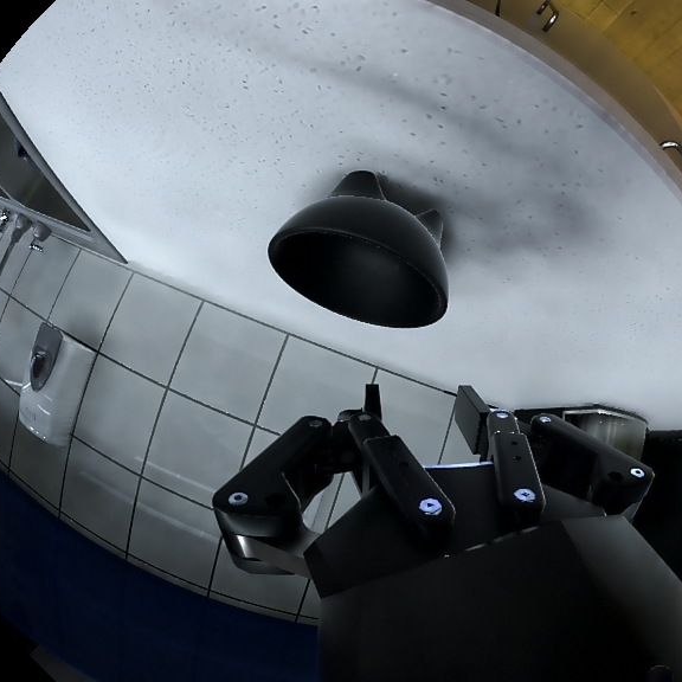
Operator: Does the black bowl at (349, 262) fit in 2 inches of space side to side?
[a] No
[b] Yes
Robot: [a]
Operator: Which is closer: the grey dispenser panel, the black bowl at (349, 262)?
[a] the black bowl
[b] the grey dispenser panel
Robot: [a]
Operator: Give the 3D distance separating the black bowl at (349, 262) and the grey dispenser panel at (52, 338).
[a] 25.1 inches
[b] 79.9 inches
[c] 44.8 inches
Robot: [a]
